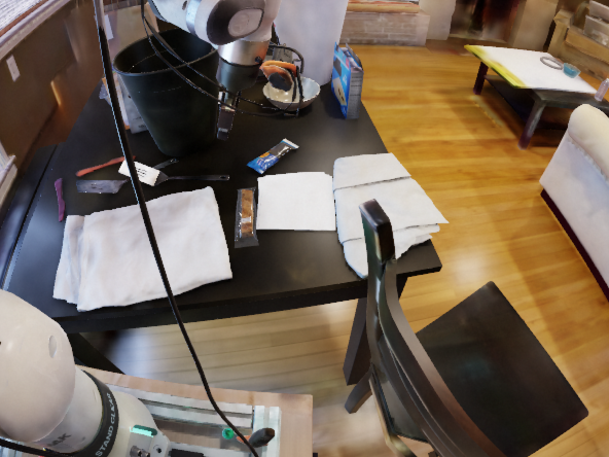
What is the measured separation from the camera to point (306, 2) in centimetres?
91.5

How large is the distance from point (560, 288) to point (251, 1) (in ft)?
5.856

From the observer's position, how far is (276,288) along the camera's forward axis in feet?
2.243

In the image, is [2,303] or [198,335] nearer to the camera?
[2,303]

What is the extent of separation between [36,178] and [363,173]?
1.424 metres

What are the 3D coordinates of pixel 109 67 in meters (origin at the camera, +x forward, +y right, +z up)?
(0.182, -0.113, 0.090)

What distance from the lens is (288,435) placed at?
1.708ft

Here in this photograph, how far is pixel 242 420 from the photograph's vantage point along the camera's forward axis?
0.502 m

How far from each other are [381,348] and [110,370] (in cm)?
81.9

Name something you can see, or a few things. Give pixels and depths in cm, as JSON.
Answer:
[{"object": "paper towel", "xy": [311, 211], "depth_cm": 80.3}, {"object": "blue snack box", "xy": [353, 73], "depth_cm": 92.8}, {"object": "black chair", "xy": [421, 389], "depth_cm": 36.4}]

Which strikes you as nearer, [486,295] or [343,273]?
[343,273]

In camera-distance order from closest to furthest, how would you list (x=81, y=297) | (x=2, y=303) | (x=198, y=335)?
(x=2, y=303), (x=81, y=297), (x=198, y=335)

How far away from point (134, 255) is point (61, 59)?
6.344 ft

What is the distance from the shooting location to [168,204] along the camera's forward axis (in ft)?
2.615

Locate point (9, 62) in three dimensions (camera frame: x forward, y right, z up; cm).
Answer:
(128.8, -141.9, 77.3)

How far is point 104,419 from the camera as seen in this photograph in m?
0.359

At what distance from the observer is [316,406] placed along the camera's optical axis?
123.4cm

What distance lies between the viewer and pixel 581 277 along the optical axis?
1.546 metres
